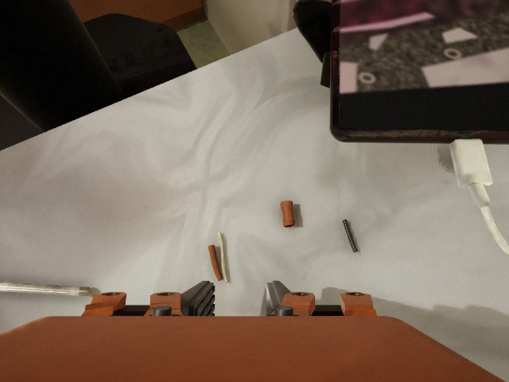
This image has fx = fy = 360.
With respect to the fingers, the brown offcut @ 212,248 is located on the left.
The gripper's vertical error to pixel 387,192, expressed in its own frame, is 2.6 inches up.
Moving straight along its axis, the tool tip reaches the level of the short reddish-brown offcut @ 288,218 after 1.7 inches.
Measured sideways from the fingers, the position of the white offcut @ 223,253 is 0.5 inches left.
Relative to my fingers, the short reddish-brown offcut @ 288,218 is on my right.
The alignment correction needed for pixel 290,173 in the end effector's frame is 1.3 inches right and 3.1 inches up.
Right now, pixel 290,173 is 4.2 inches from the gripper tips.
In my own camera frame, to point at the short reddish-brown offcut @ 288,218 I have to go up.
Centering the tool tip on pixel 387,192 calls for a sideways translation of 4.1 inches right.
